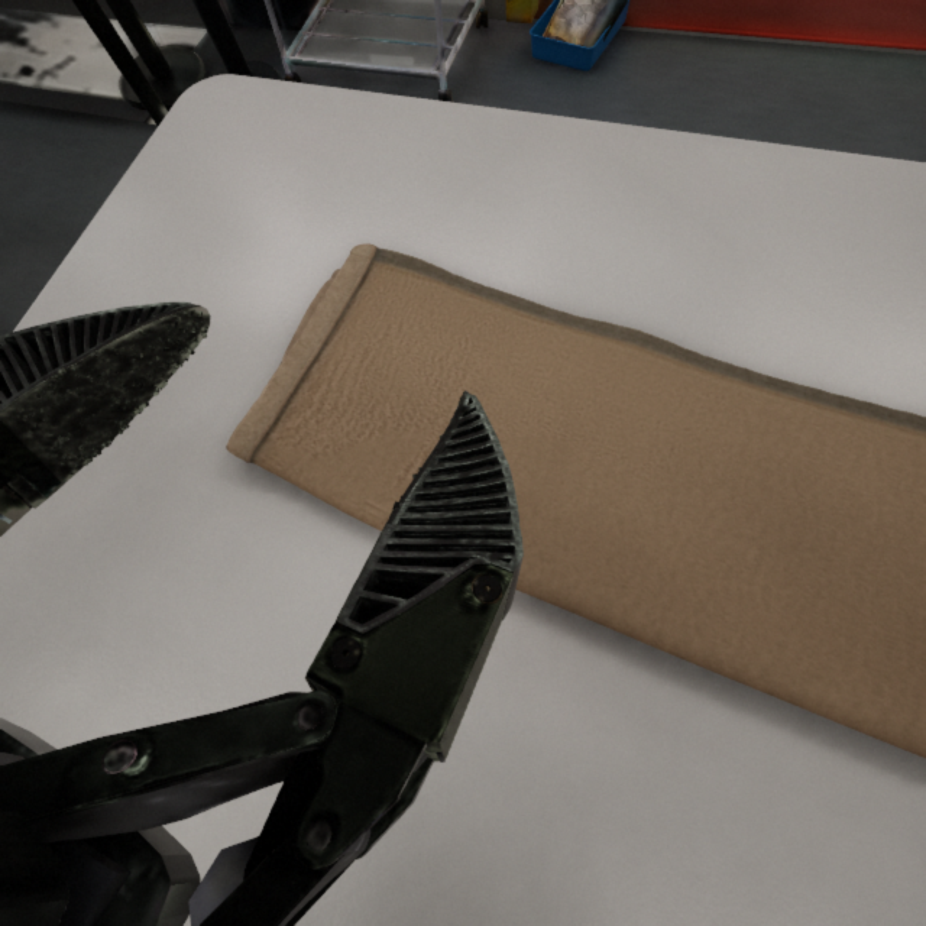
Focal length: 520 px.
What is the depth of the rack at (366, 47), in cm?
163.6
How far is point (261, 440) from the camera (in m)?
0.294
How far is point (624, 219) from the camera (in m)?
0.348
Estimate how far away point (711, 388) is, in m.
0.289
